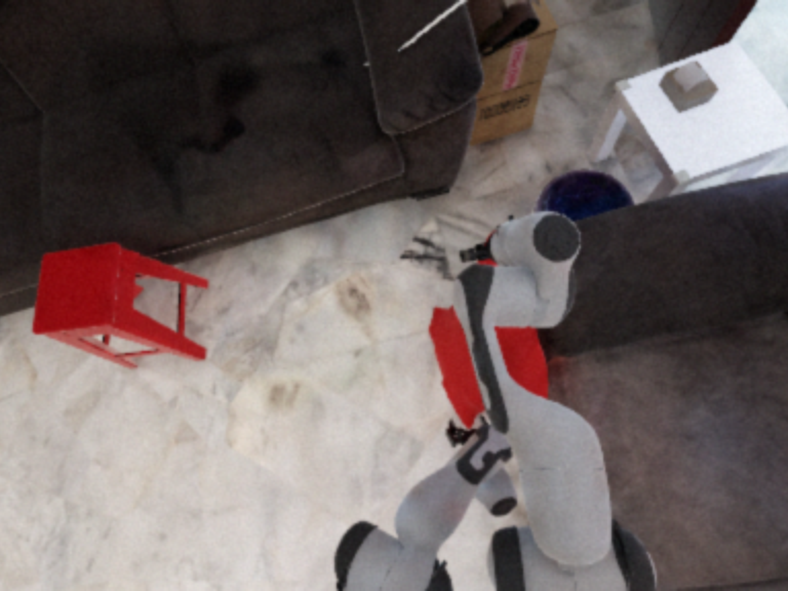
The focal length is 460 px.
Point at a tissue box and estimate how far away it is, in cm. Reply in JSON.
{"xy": [686, 81], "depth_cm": 120.8}
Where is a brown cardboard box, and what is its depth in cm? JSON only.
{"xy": [503, 115], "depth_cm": 159.0}
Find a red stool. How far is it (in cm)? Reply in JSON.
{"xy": [85, 284], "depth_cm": 129.8}
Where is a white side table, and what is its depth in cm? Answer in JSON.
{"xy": [719, 138], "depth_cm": 121.6}
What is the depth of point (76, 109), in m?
1.516
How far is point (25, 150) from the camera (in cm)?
151.1
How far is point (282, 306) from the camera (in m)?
1.674
